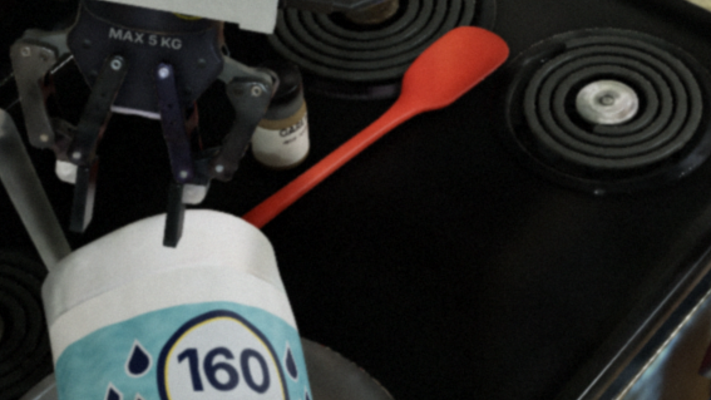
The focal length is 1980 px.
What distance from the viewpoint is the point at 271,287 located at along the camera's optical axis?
1.273m

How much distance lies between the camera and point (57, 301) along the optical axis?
1275mm

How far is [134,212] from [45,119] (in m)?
0.494

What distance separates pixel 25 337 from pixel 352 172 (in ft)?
0.923

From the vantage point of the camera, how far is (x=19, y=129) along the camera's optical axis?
5.246 ft

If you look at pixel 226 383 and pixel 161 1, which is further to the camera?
pixel 226 383

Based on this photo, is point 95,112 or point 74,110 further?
point 74,110

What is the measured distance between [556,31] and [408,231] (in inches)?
9.78

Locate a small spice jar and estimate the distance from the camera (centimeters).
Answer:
(280,147), 152.6 centimeters

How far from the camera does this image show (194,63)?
1026mm

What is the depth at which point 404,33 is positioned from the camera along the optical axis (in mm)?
1633

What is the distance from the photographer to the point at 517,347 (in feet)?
4.674

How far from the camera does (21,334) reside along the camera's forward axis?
1444 mm

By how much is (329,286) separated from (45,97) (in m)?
0.467

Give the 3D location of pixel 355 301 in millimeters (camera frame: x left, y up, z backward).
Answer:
(0, -75, -1462)

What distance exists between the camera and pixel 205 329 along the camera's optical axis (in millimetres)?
1223

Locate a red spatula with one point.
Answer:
(472, 63)

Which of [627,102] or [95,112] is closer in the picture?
[95,112]

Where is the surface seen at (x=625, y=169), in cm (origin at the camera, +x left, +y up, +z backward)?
(-21.4, 2.4, -157.0)
